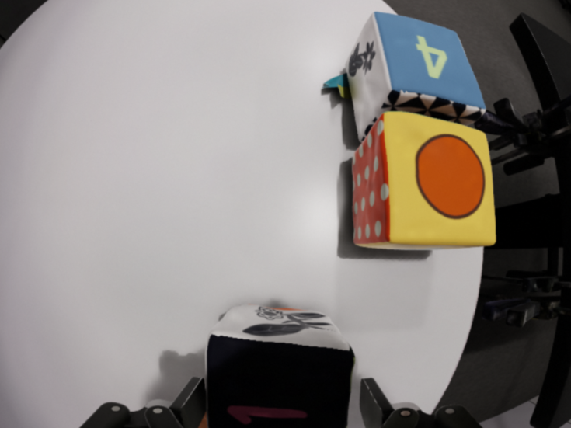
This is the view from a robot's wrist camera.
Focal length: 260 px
<question>Distance from camera: which is greater, pixel (450, 27) or the multicolour cube located at (399, 172)?
a. pixel (450, 27)
b. the multicolour cube located at (399, 172)</question>
<answer>a.</answer>
<question>what's the real distance pixel (381, 123) to the multicolour cube located at (399, 172)
a. 3 centimetres
b. 2 centimetres</question>
<answer>a.</answer>
<question>Which is nearer to the camera, would you say: pixel (381, 123) or pixel (445, 420)?
a. pixel (445, 420)
b. pixel (381, 123)</question>
<answer>a.</answer>
<question>Is the distance from the camera to pixel (458, 83) greater than the distance to pixel (347, 53)?
a. Yes
b. No</question>
<answer>b.</answer>
